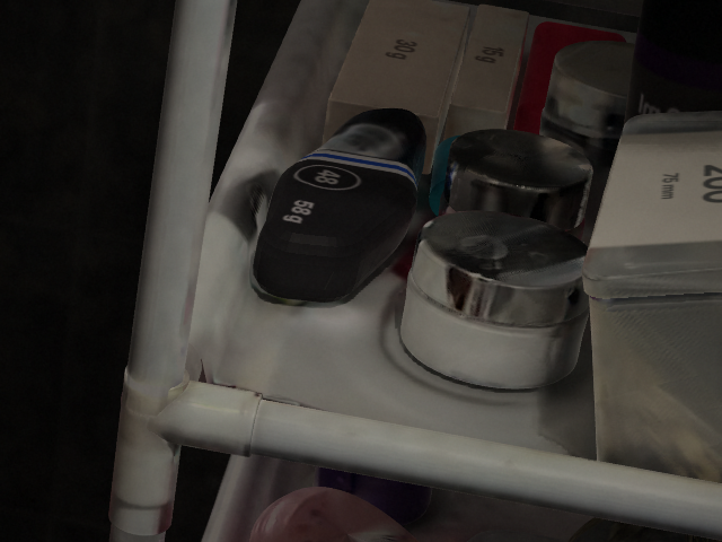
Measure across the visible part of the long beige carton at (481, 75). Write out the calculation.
Physical size ≈ 2.3 cm
Endpoints: (459, 70), (516, 83)
Apparent size = √((516 − 459)² + (83 − 70)²) = 58 px
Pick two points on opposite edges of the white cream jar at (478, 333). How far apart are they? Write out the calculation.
Physical size ≈ 5.6 cm
Endpoints: (403, 318), (578, 353)
Apparent size = √((578 − 403)² + (353 − 318)²) = 178 px
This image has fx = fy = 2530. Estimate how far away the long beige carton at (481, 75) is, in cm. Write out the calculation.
Depth = focal length × physical size ÷ apparent size = 2530 × 2.3 ÷ 58 = 100.3 cm
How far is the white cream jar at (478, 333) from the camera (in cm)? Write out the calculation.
Depth = focal length × physical size ÷ apparent size = 2530 × 5.6 ÷ 178 = 79.6 cm
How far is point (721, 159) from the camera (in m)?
0.759
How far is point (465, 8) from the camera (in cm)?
103.8
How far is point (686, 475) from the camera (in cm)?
73.1
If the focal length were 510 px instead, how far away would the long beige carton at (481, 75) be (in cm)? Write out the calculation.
Depth = focal length × physical size ÷ apparent size = 510 × 2.3 ÷ 58 = 20.2 cm
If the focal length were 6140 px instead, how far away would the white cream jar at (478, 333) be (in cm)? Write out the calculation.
Depth = focal length × physical size ÷ apparent size = 6140 × 5.6 ÷ 178 = 193.2 cm
